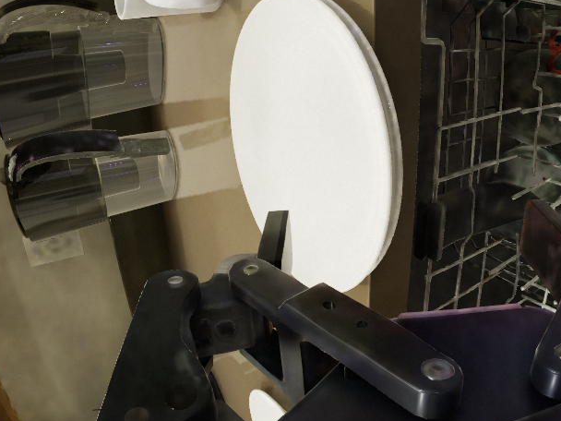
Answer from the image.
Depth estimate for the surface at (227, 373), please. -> The camera sees the surface at (227, 373) at a depth of 754 millimeters.
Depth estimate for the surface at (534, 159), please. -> The camera sees the surface at (534, 159) at a depth of 491 millimeters.
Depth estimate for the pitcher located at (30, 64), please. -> The camera sees the pitcher located at (30, 64) at a depth of 534 millimeters.
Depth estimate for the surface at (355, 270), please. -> The camera sees the surface at (355, 270) at a depth of 265 millimeters.
